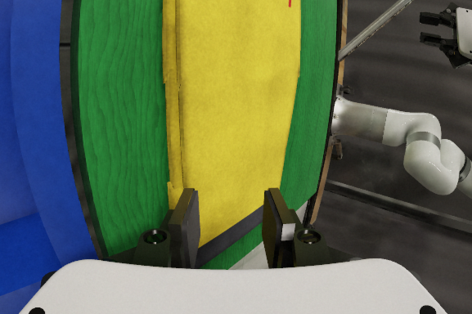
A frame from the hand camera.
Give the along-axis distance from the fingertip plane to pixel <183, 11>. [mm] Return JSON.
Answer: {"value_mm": 7}
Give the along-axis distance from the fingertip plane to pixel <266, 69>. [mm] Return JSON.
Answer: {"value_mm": 73}
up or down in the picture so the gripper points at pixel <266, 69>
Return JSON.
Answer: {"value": "up"}
